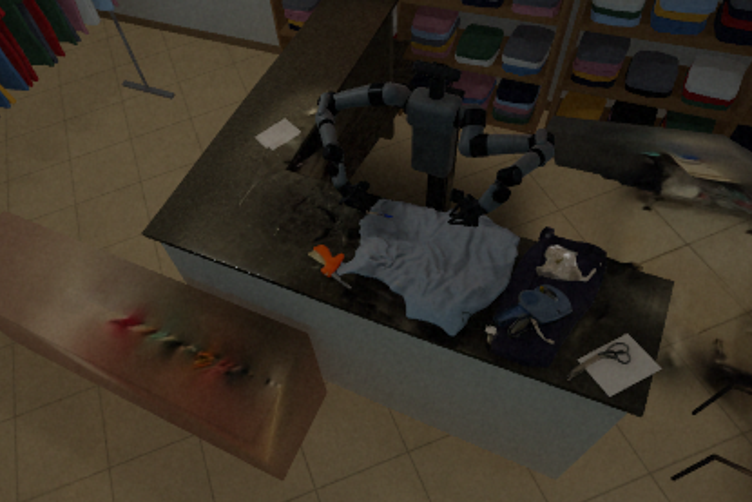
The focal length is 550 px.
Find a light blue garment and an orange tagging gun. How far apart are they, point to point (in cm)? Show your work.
Light blue garment: pixel (412, 267), depth ≈ 200.0 cm
Orange tagging gun: pixel (334, 263), depth ≈ 207.3 cm
Offset in the image plane ≈ 28.1 cm
Depth offset = 207.3 - 200.0 = 7.3 cm
Straight-line distance = √(offset in the image plane² + depth offset²) = √(28.1² + 7.3²) = 29.0 cm
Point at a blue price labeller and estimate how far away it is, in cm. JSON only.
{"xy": [546, 303], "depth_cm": 180.6}
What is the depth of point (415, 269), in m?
1.99
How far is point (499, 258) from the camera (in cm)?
200.1
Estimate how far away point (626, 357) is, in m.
1.75
